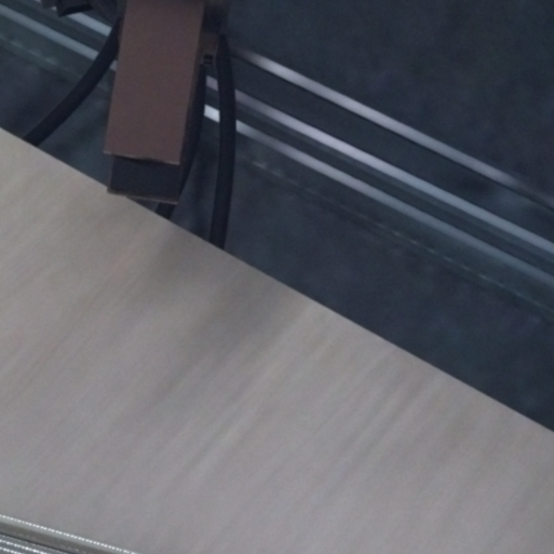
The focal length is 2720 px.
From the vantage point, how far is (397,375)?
106.0 cm

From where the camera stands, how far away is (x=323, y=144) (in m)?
1.908

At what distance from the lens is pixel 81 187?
1.116 m

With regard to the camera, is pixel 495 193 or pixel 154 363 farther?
pixel 495 193

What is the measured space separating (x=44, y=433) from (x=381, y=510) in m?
0.131

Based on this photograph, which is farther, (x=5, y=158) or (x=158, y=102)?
(x=5, y=158)

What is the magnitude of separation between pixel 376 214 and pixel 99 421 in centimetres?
89.5

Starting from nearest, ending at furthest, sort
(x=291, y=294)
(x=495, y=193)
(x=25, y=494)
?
1. (x=25, y=494)
2. (x=291, y=294)
3. (x=495, y=193)

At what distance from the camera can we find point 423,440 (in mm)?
1040

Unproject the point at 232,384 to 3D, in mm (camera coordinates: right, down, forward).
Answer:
(-17, 42, 1054)

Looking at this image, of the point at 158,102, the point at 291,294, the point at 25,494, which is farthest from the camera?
the point at 291,294

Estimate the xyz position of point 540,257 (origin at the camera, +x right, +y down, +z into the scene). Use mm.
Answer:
(179, -13, 1850)

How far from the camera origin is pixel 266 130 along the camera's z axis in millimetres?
1925

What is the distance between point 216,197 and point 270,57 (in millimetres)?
131

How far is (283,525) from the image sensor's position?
1.012 meters

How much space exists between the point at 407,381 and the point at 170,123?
0.564 ft

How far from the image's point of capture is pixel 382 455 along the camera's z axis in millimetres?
1035

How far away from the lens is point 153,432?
1.037 m

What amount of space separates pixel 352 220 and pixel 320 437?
906 mm

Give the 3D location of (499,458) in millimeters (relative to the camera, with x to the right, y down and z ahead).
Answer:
(84, 69, 1036)

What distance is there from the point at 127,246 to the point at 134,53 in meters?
0.166

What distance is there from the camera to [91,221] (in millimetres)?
1104
